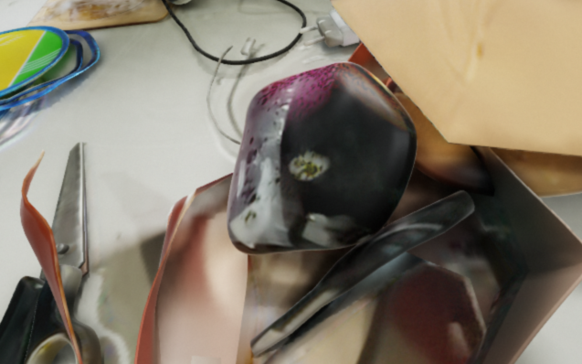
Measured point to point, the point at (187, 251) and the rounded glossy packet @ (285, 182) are 8.4 cm apart.
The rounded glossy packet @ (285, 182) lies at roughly 12.4 cm from the camera.
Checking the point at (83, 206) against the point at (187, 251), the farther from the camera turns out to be the point at (83, 206).
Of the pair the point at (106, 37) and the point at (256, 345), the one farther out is the point at (106, 37).
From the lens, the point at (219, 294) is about 16.2 cm away.
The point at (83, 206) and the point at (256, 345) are 14.3 cm apart.
